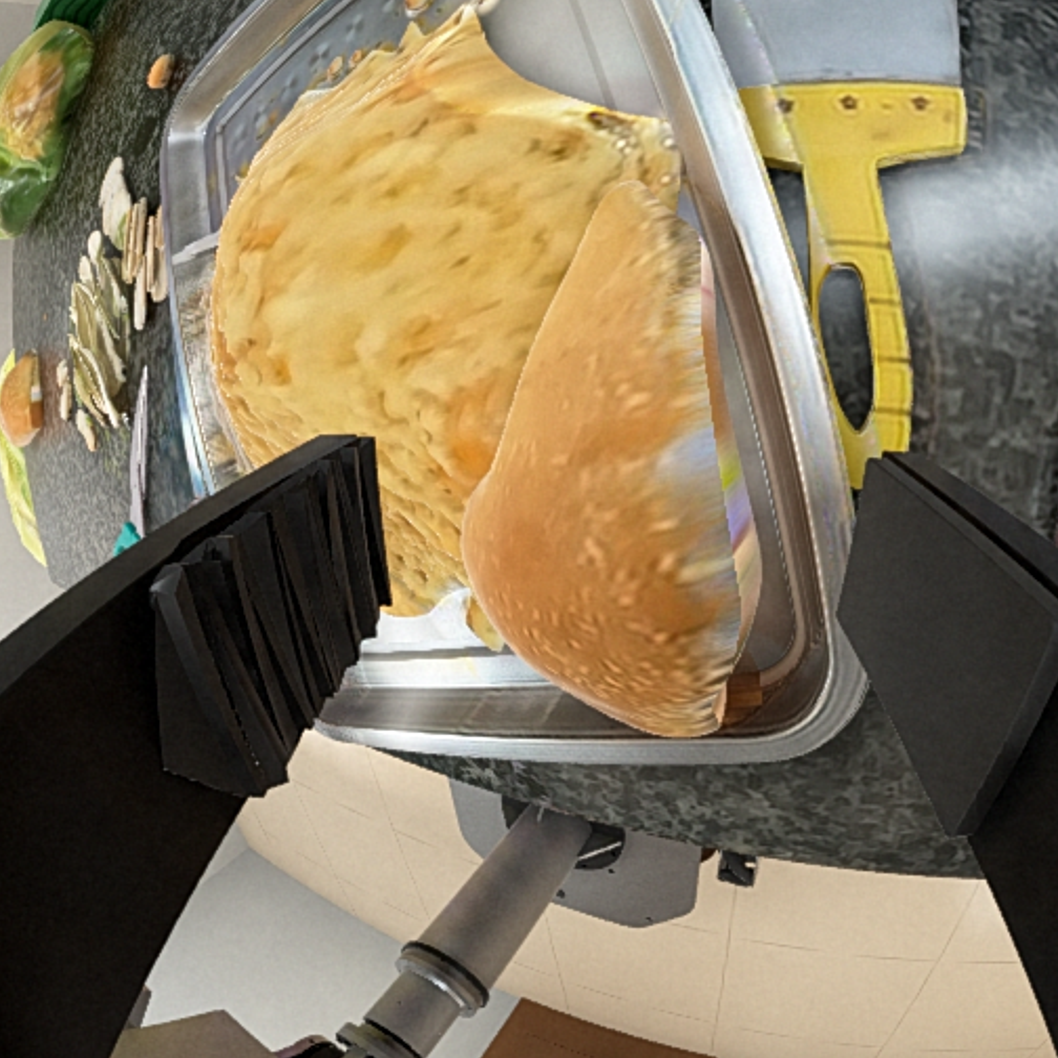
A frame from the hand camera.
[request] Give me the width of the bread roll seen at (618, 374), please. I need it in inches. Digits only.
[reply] 2.4
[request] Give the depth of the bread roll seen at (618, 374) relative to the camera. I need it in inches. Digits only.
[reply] 4.6
